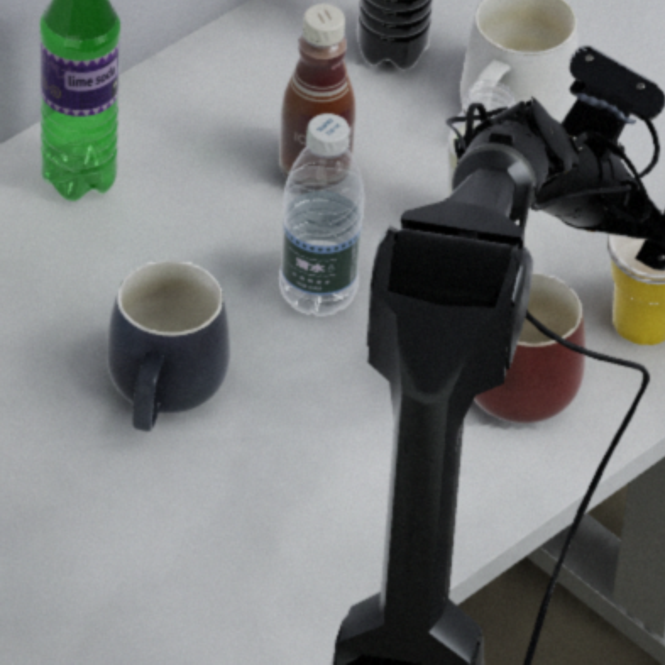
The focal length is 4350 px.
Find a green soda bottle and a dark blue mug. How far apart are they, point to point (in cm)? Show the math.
Green soda bottle: at (80, 156), depth ≈ 335.8 cm
Dark blue mug: at (180, 302), depth ≈ 327.4 cm
Offset in the image plane ≈ 14.1 cm
Depth offset = 335.8 − 327.4 = 8.4 cm
Distance = √(offset in the image plane² + depth offset²) = √(14.1² + 8.4²) = 16.4 cm
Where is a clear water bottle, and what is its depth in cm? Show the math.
Pixel: (308, 247)
Edges: (282, 212), (361, 216)
Span in the image = √((361 − 282)² + (216 − 212)²) = 79 px
Real span ≈ 5.9 cm
Distance from the camera = focal length × real span ÷ span in the image = 4350 × 5.9 ÷ 79 = 324.9 cm
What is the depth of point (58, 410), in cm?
324.3
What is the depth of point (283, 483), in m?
3.211
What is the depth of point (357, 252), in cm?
330.6
